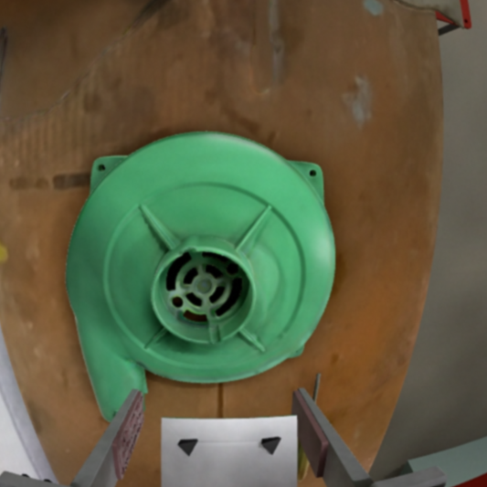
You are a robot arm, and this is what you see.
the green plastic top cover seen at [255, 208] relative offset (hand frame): right by 0.021 m / up by 0.108 m / forward by 0.027 m
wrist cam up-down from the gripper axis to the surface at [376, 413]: down by 0.068 m
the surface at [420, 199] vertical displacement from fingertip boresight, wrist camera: up by 0.119 m
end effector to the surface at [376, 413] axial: 0.092 m
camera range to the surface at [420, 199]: 0.211 m
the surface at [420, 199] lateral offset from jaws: right by 0.146 m
